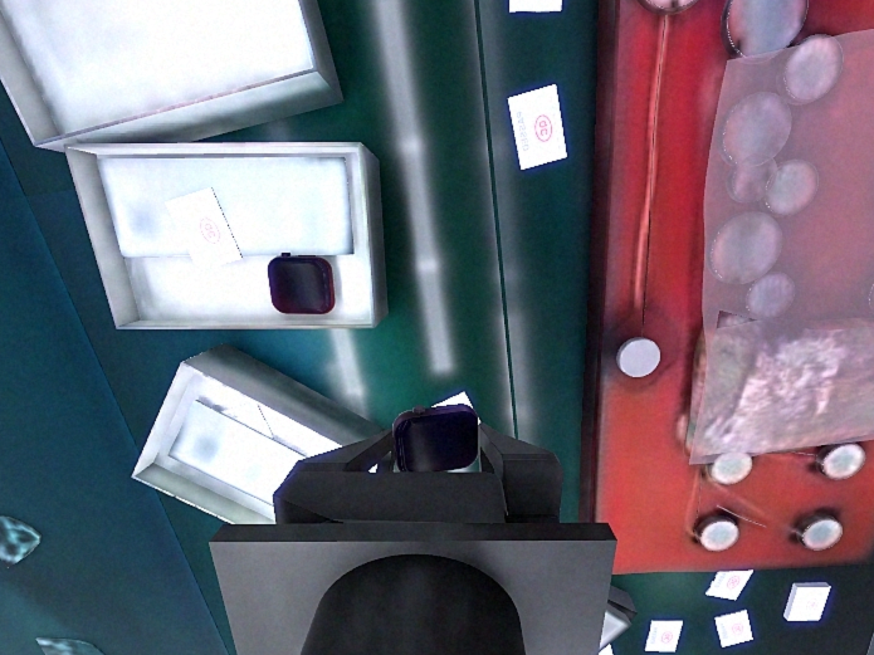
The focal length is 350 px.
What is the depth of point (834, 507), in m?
0.303
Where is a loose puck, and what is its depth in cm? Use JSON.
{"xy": [641, 357], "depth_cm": 25.9}
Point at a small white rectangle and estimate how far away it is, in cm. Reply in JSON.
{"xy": [533, 131], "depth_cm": 24.8}
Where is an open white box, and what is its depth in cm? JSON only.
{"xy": [309, 412], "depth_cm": 28.0}
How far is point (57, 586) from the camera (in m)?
0.373
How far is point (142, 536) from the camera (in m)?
0.354
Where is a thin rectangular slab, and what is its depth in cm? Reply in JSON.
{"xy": [316, 220], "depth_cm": 23.3}
